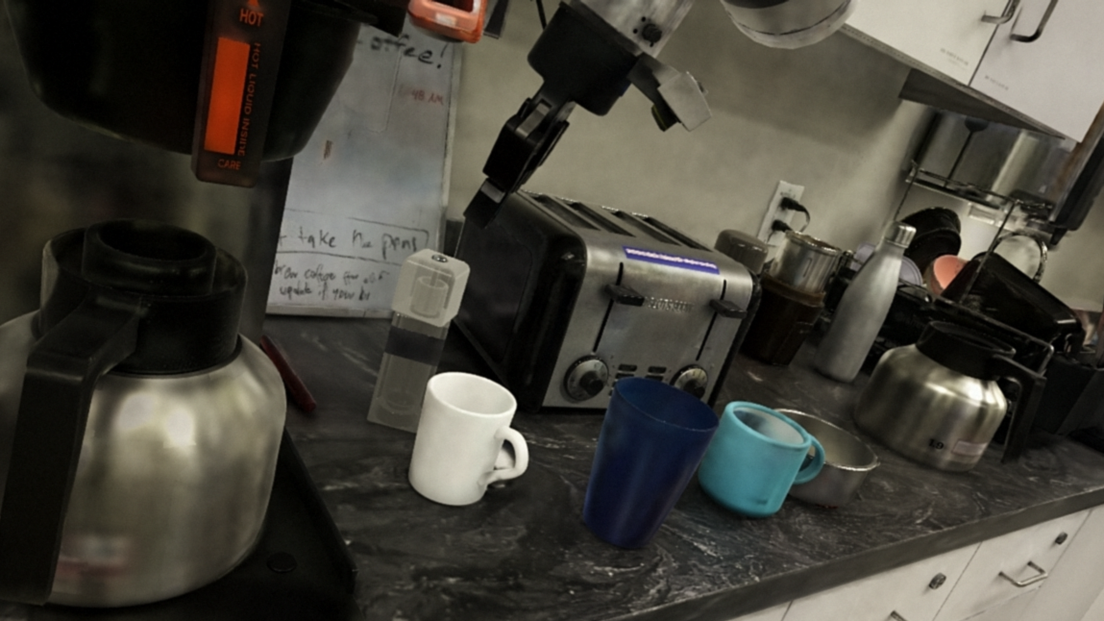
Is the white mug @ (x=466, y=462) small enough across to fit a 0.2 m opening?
yes
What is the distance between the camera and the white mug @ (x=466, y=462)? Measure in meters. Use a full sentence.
Judging by eye, the white mug @ (x=466, y=462) is 0.570 m from the camera.
